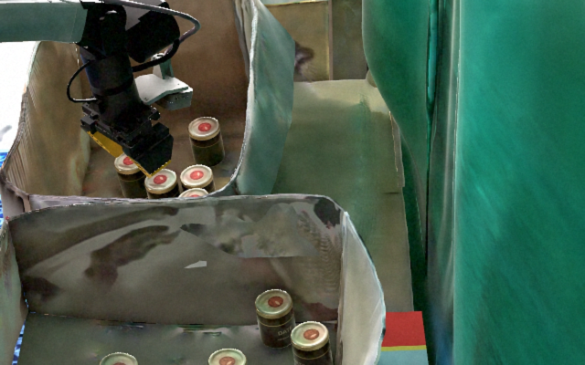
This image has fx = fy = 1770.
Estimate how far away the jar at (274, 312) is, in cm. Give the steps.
Real size ≈ 7.6 cm
Edges: (271, 290), (279, 348)
Size in pixels = √((279 - 271)² + (348 - 290)²) = 59 px
Distance = focal length × real size / size in pixels = 1770 × 7.6 / 59 = 228.0 cm
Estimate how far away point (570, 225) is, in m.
1.513
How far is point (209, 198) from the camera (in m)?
2.226
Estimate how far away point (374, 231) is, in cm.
257.5
